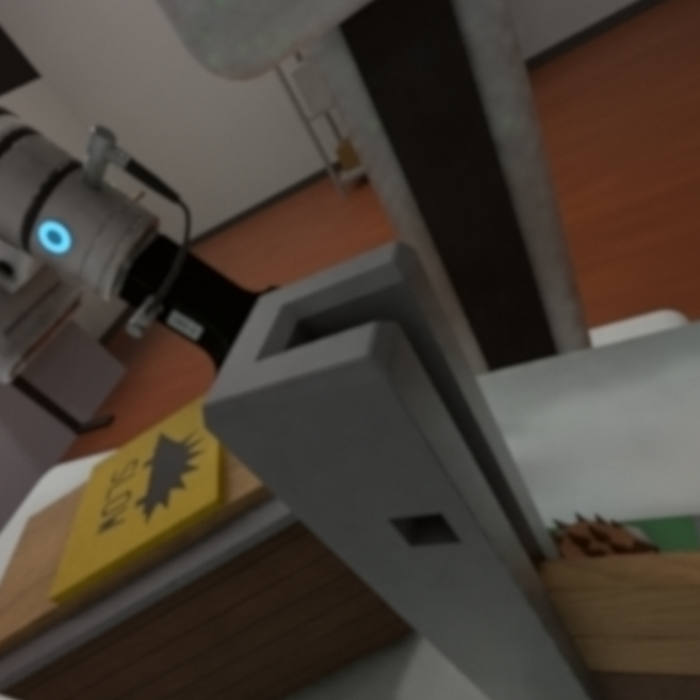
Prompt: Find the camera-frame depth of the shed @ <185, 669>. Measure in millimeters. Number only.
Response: 202

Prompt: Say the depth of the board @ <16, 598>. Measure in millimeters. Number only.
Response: 194

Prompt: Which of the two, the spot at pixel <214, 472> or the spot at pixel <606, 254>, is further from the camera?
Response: spot at pixel <606, 254>

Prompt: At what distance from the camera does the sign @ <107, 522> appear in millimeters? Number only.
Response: 193

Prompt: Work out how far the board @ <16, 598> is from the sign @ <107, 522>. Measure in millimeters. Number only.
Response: 54

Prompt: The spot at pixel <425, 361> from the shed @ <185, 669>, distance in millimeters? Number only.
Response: 216

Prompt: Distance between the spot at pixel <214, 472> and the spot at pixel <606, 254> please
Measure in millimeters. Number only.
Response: 1719

